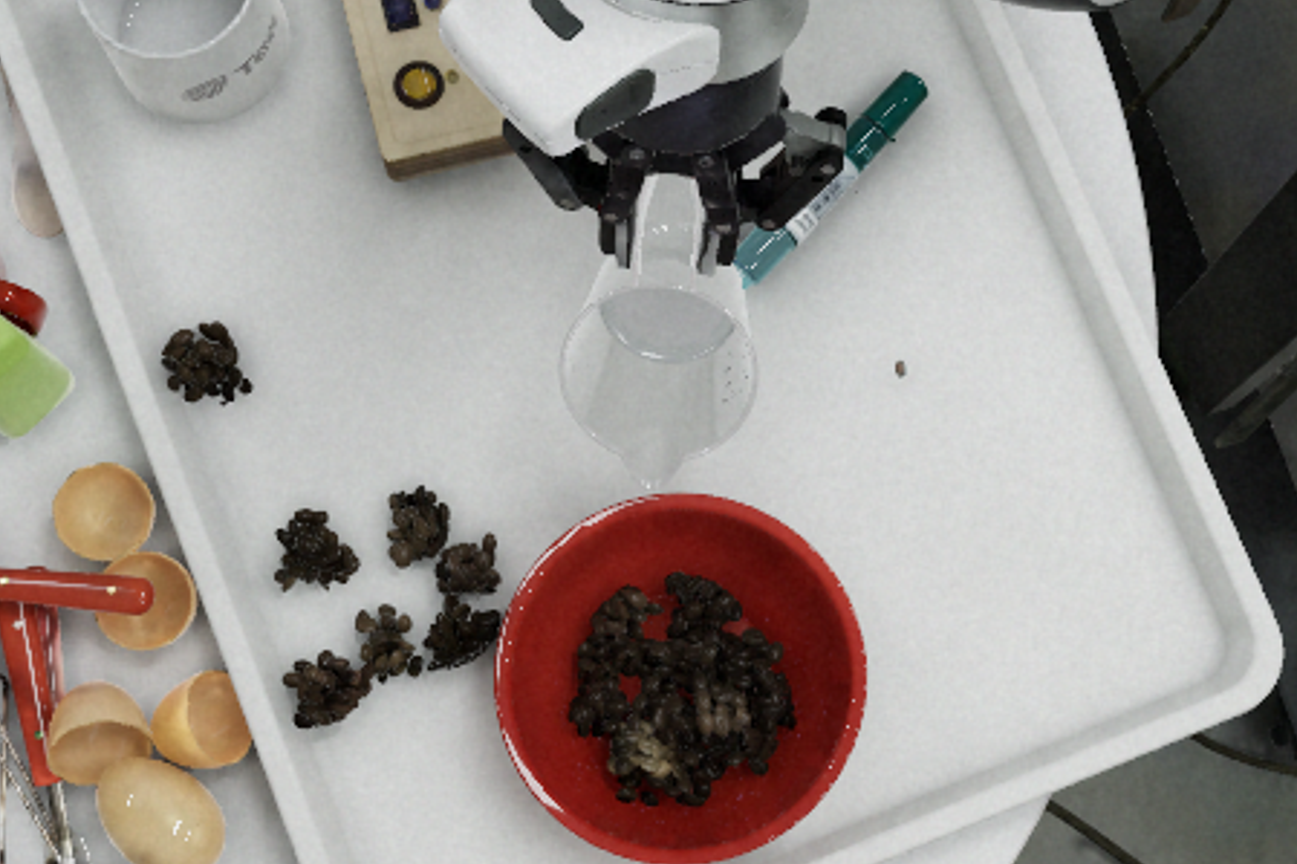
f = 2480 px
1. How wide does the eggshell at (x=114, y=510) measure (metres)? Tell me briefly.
The eggshell at (x=114, y=510) measures 0.045 m across.
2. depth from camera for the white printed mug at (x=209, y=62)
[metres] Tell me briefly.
From the lens, the white printed mug at (x=209, y=62) is about 1.096 m away.
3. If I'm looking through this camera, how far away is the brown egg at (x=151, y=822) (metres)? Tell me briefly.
Seen from the camera, the brown egg at (x=151, y=822) lies at a depth of 1.074 m.
